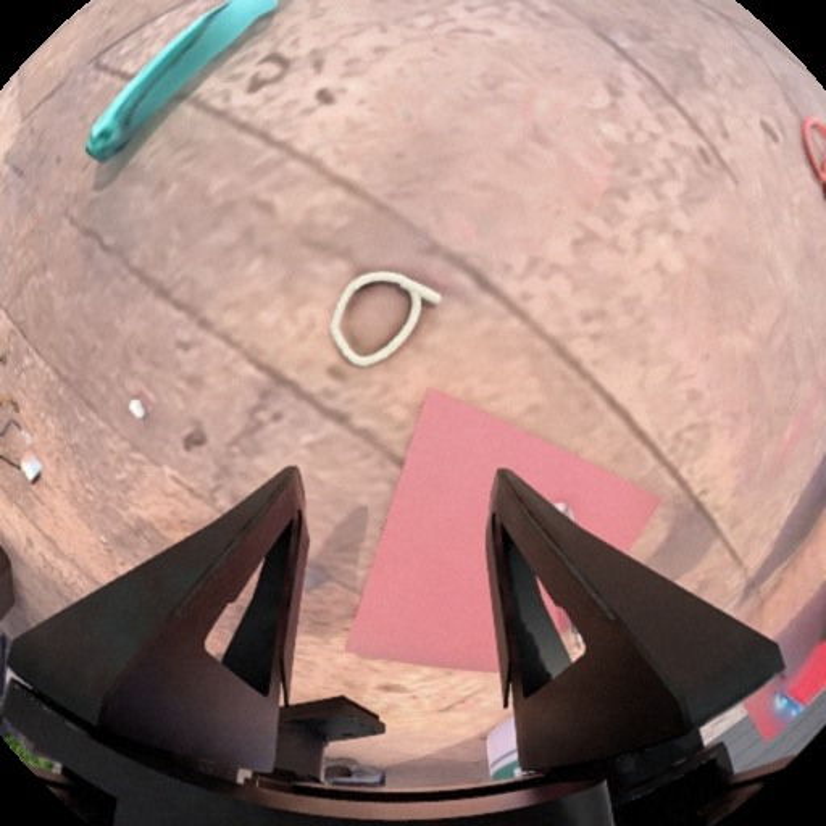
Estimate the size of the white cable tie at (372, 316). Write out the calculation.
Actual span ≈ 4.8 cm
Opposite edges: (342, 351), (407, 277)
Apparent span = √((407 - 342)² + (351 - 277)²) = 98 px
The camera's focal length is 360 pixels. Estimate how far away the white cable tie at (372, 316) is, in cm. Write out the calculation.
Distance from the camera = focal length · actual span / apparent span = 360 · 4.8 / 98 = 17.6 cm
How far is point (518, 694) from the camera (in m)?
0.07
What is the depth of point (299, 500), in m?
0.09
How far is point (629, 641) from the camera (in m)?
0.03
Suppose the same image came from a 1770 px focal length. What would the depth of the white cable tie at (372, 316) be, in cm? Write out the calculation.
Distance from the camera = focal length · actual span / apparent span = 1770 · 4.8 / 98 = 86.7 cm
